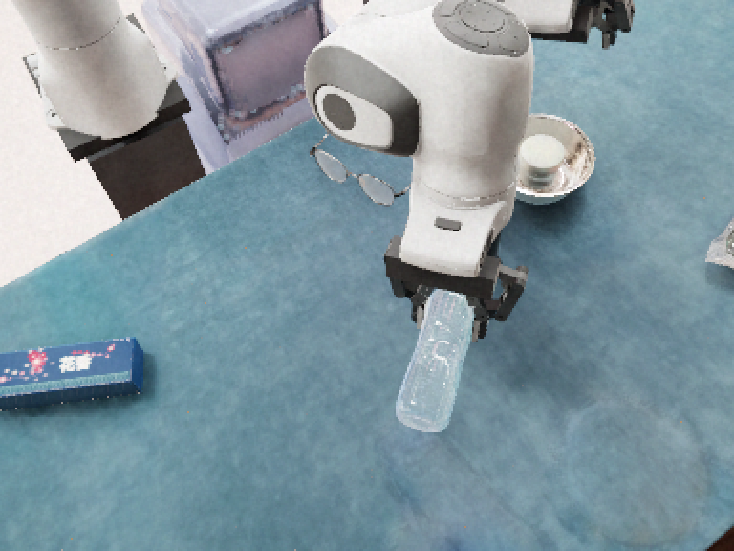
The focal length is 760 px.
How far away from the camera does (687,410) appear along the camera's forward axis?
0.797m

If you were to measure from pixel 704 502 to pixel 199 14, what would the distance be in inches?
36.30

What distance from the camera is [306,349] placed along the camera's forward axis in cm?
86.3

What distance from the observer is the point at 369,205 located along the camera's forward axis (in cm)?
96.0

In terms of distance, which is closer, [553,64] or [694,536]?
[694,536]

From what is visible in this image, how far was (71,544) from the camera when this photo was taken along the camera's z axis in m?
0.770

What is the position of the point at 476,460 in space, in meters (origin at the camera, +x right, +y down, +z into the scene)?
(0.115, 0.192, 0.785)

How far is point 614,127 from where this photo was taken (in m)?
1.002

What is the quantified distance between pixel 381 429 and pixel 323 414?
0.065 meters

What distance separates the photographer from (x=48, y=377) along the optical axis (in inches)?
32.36

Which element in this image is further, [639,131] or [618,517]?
[639,131]

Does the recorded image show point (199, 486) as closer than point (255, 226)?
Yes

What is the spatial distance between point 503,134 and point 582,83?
0.560m

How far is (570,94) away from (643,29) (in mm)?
174

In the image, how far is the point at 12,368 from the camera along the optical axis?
2.723ft

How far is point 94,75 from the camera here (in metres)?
0.947

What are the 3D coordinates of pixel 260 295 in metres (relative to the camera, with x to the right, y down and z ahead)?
(-0.125, 0.024, 0.903)
